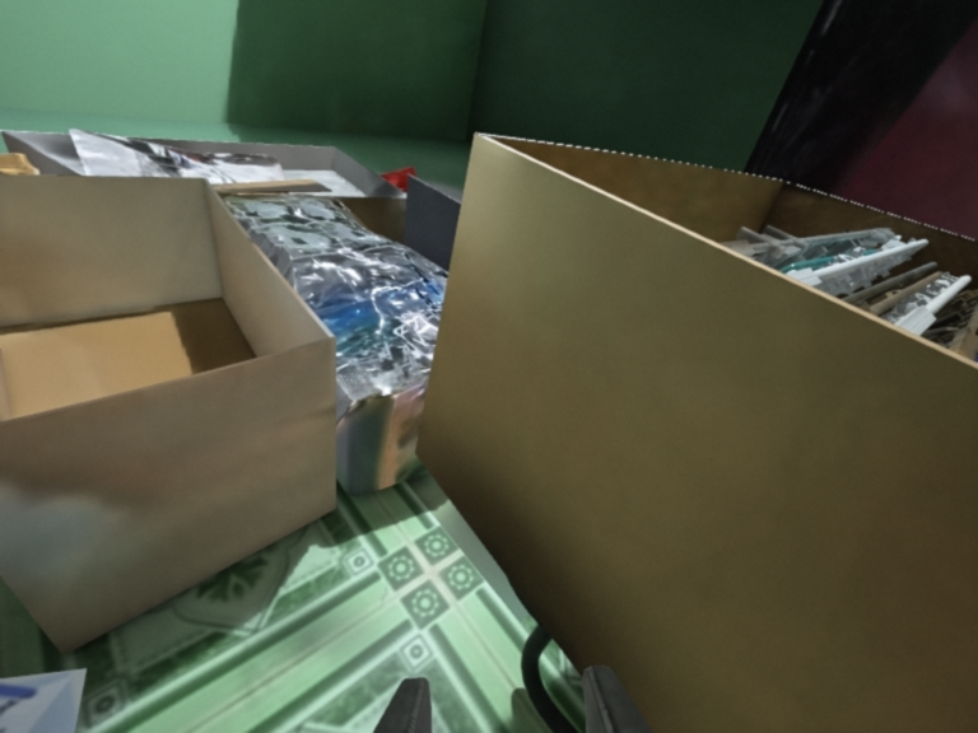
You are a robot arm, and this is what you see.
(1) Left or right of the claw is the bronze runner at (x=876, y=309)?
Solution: To bring the tool in line with the bronze runner at (x=876, y=309), nudge it right.
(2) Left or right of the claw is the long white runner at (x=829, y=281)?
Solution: To bring the tool in line with the long white runner at (x=829, y=281), nudge it right.
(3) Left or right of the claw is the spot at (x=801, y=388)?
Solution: To bring the tool in line with the spot at (x=801, y=388), nudge it right.
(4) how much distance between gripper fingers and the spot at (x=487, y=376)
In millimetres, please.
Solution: The separation between the fingertips and the spot at (x=487, y=376) measures 114 millimeters.
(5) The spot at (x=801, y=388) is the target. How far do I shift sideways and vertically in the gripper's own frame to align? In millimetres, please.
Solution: Aligning the claw with the spot at (x=801, y=388) in the gripper's frame takes 63 millimeters to the right and 53 millimeters up.
